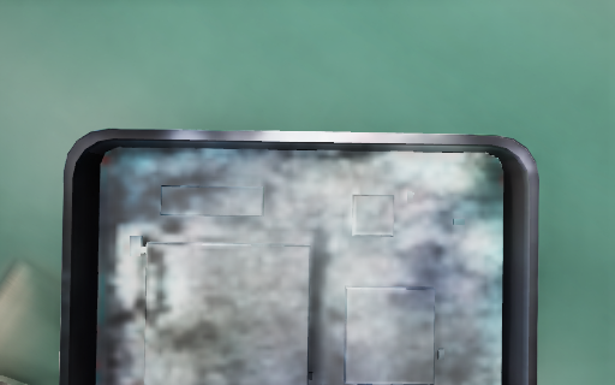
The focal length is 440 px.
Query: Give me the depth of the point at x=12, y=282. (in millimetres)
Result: about 126 millimetres
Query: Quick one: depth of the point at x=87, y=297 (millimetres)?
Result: about 75 millimetres
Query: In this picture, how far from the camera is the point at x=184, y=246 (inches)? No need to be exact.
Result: about 3 inches
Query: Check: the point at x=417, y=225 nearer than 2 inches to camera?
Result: no
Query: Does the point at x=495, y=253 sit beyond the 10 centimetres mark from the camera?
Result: no
